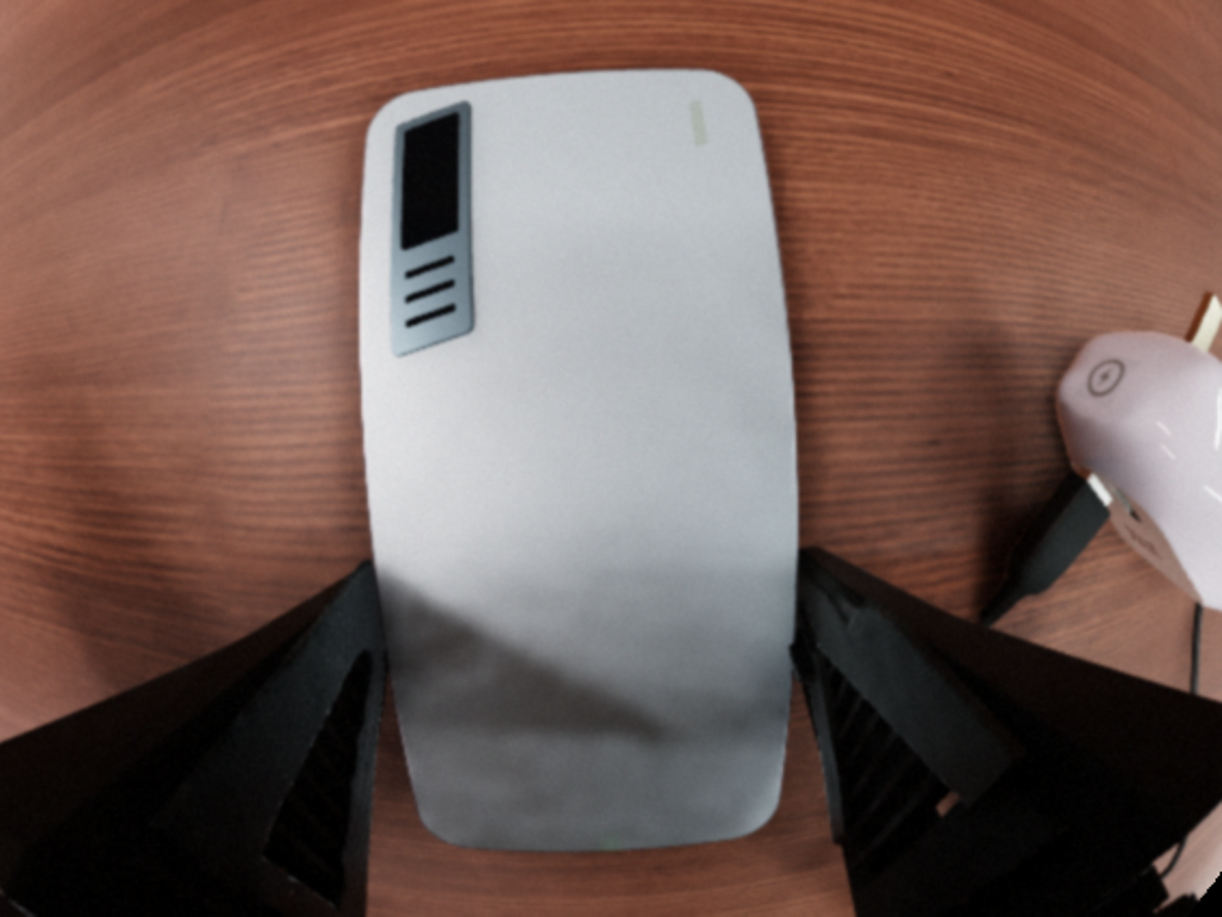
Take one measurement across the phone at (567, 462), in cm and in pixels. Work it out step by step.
Actual span ≈ 7.1 cm
Edges: (363, 474), (797, 449)
Span in the image = √((797 − 363)² + (474 − 449)²) = 435 px
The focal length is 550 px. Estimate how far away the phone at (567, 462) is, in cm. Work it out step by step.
Distance = focal length × actual span / span in the image = 550 × 7.1 / 435 = 9.0 cm
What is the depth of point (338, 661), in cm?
6.8
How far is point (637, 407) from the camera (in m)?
0.085
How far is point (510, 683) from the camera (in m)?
0.084
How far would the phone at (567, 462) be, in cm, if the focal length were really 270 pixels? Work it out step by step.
Distance = focal length × actual span / span in the image = 270 × 7.1 / 435 = 4.4 cm
